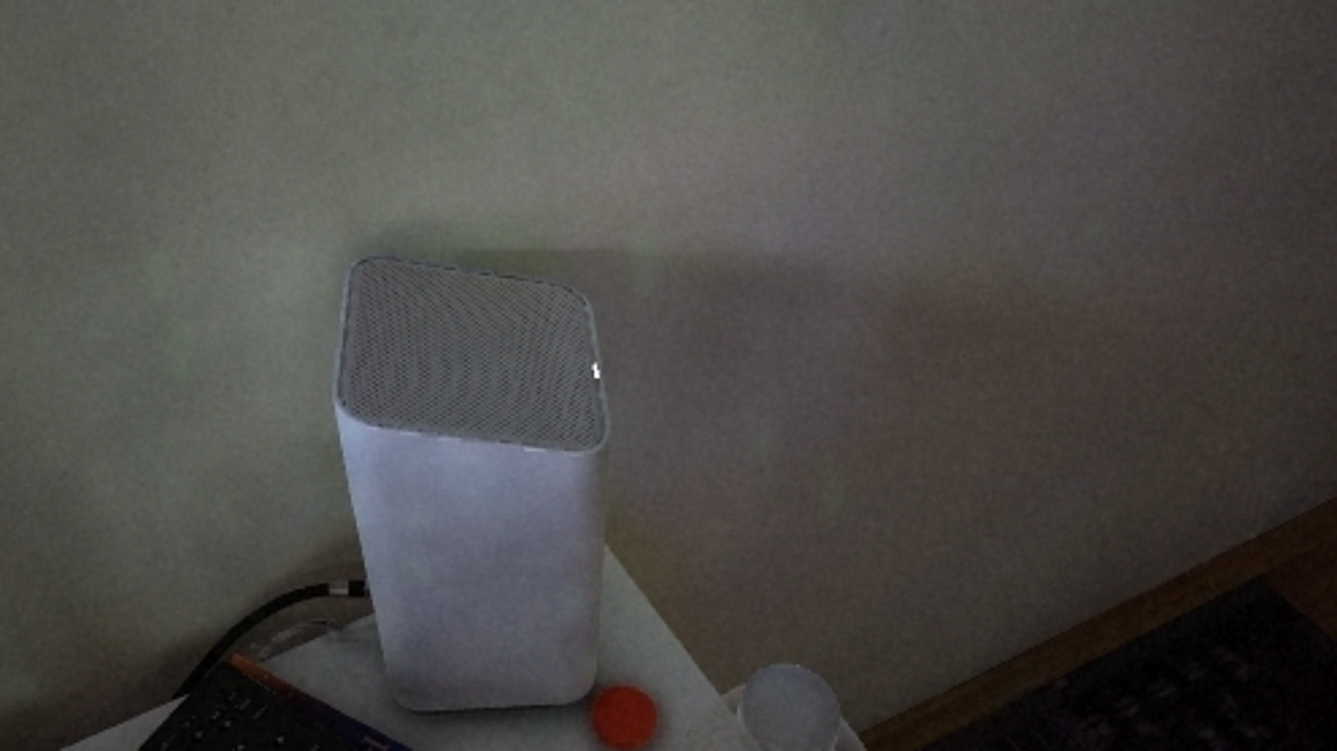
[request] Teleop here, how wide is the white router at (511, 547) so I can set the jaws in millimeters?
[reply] 100mm
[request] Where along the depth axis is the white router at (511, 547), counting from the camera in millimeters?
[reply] 440mm
